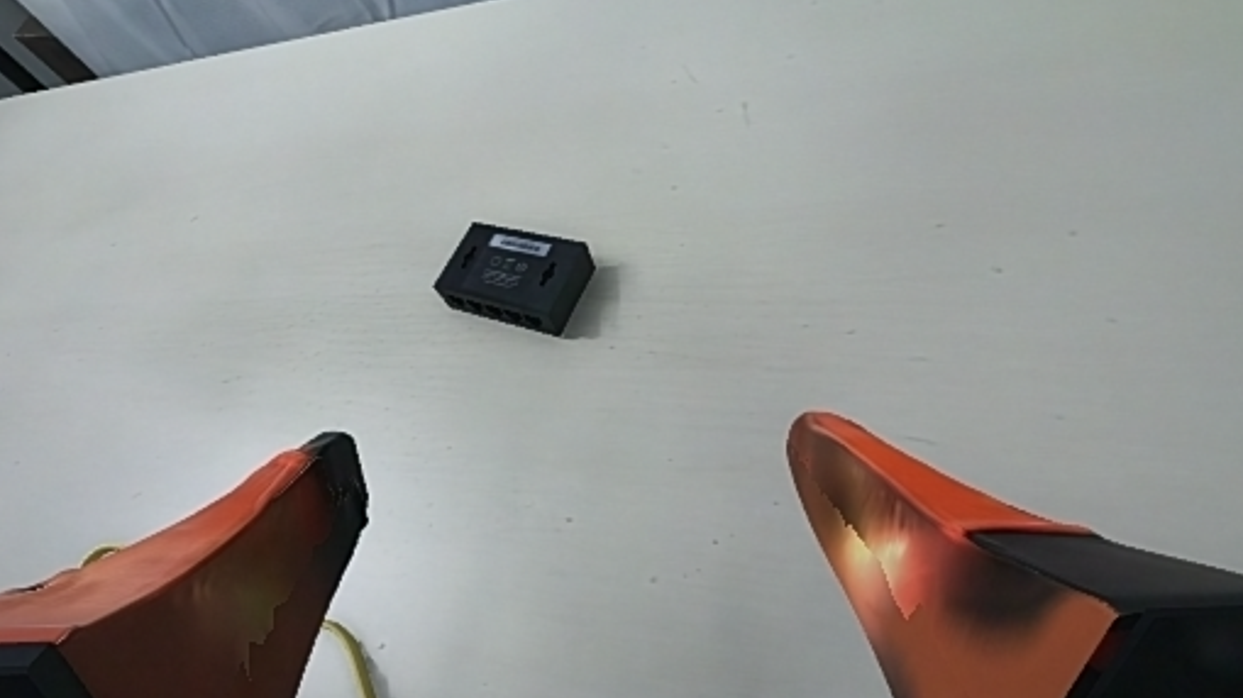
| width of the black network box in scene | 57 mm |
| depth to the black network box | 327 mm |
| the black network box estimated length | 85 mm |
